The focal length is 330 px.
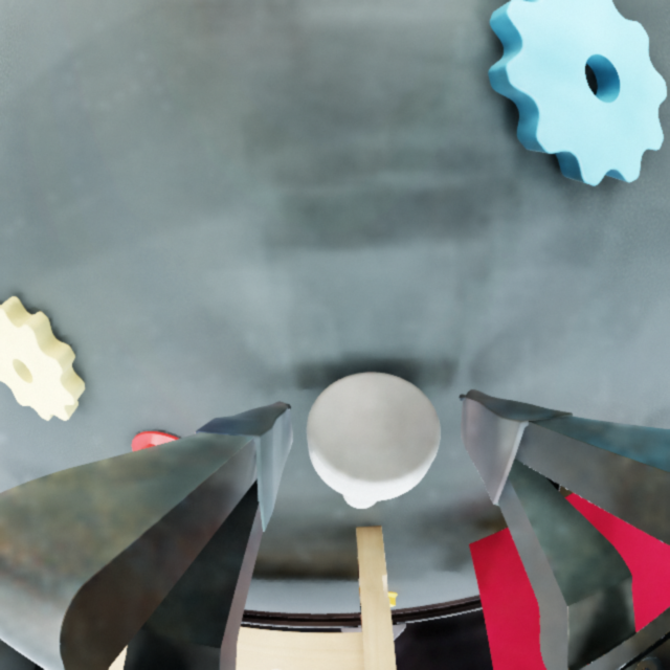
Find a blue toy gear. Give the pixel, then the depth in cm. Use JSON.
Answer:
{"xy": [580, 129], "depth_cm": 4.7}

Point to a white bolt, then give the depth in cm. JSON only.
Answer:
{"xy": [362, 456], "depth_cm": 7.2}

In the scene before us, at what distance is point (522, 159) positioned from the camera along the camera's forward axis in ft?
0.200

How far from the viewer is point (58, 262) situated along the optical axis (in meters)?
0.073

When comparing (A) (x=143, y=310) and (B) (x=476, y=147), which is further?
(A) (x=143, y=310)

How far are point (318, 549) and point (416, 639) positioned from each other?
0.982ft

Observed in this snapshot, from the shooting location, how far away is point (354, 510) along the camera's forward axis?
0.463 ft

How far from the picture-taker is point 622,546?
0.284 feet

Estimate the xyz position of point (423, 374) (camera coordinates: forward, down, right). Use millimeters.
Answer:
(95, 12, 26)

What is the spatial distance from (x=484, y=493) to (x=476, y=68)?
0.542 feet

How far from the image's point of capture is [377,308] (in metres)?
0.083

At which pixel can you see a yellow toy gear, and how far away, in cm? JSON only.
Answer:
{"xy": [26, 337], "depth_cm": 7.6}

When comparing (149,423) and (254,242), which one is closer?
(254,242)

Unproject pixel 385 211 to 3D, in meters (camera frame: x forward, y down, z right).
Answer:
(0.070, -0.027, 0.011)

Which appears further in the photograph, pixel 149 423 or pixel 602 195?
pixel 149 423

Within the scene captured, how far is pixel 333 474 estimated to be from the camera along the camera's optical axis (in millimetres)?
70

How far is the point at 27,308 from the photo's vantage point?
0.266 ft

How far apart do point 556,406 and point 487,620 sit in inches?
4.42

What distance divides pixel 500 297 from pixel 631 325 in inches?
2.44

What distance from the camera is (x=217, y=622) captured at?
0.038 m
